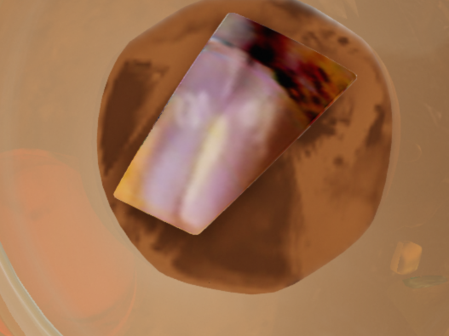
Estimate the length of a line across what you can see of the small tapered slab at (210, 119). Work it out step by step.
Physical size: about 2.6 cm
Endpoints: (172, 94), (274, 161)
Apparent size = sqrt((274 - 172)^2 + (161 - 94)^2) = 122 px
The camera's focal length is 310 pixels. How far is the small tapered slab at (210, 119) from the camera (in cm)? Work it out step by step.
Depth = focal length * physical size / apparent size = 310 * 2.6 / 122 = 6.6 cm
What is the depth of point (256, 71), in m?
0.06
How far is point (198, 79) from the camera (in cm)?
6.3
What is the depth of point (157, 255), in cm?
7.1
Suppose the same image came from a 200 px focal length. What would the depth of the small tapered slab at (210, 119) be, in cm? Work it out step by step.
Depth = focal length * physical size / apparent size = 200 * 2.6 / 122 = 4.3 cm
